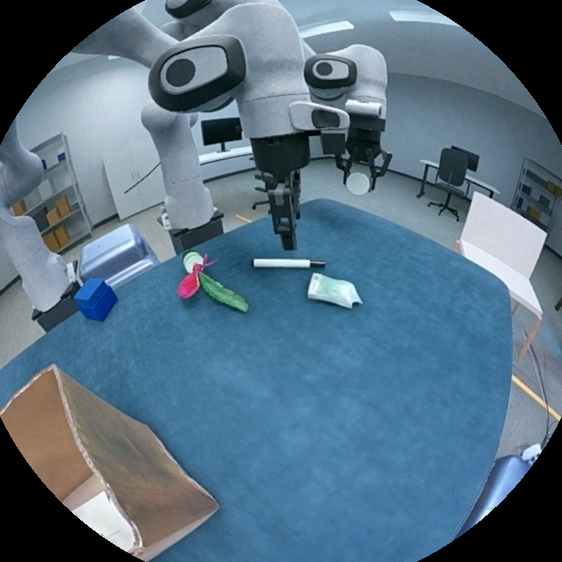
Q: The brown cardboard box located at (182, 502) and the blue toy block located at (96, 307): distance (centimeters)? Round it. Digits only.
A: 36
Q: Point (223, 376) and the white marker pen located at (259, 262): distance (centimeters)? Round it. Digits only.
A: 23
Q: The feathered shuttlecock located at (228, 297) and point (165, 148): distance (centimeters)? Round it. Digits only.
A: 42
Q: Point (42, 252) and point (154, 460): distance (centimeters)? Round it. Digits only.
A: 56
